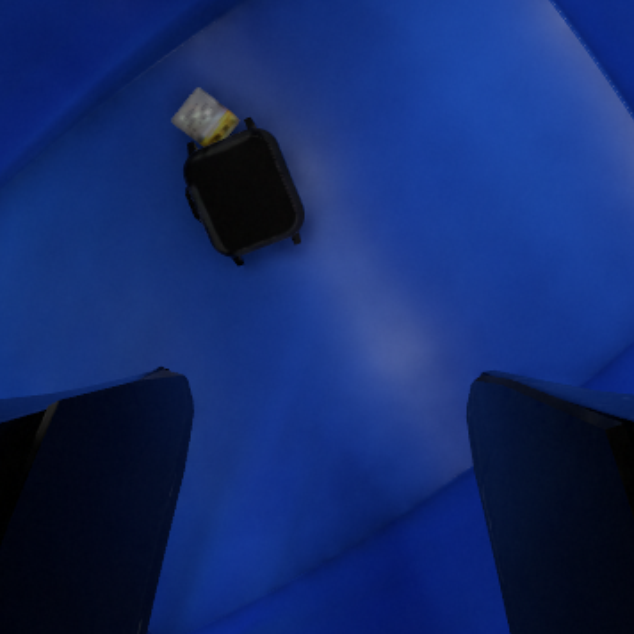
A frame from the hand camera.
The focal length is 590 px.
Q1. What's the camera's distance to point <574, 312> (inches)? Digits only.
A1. 8.8

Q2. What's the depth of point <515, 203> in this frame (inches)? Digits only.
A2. 8.6

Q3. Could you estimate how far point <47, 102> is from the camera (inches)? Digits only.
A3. 7.5

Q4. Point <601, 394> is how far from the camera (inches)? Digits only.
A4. 2.7

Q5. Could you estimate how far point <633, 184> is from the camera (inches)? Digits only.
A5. 8.5

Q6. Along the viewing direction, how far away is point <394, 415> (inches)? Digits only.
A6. 9.2

